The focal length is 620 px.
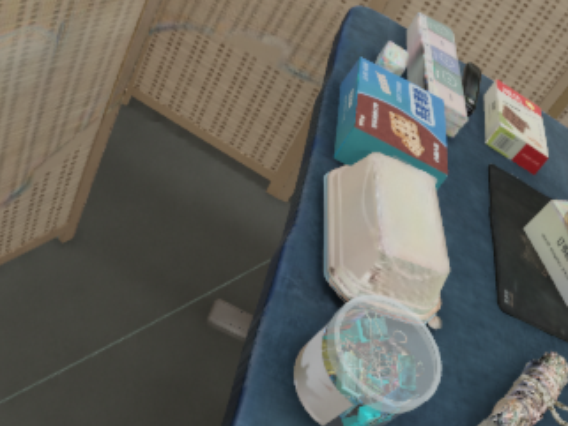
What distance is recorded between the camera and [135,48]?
39.07 inches

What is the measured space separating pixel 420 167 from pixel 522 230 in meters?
0.21

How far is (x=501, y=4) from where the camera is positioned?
128.6 cm

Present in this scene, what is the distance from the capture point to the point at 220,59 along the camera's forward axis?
1.55 m

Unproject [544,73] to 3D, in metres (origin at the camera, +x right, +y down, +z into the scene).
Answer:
(0.640, -0.326, 1.403)

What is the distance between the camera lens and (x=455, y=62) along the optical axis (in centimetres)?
94.6

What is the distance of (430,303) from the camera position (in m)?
0.60

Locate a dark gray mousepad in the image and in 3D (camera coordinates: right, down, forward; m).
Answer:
(524, 273), at (0.301, 0.082, 0.744)

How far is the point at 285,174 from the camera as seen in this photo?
1.73 metres

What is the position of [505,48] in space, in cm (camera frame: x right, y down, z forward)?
(52.6, -37.6, 136.7)

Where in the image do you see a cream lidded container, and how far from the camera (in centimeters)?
(386,202), 59.9 centimeters

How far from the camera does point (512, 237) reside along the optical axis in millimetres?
781

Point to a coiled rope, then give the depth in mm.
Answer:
(522, 400), 551 mm

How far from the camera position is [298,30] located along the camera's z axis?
4.702 ft
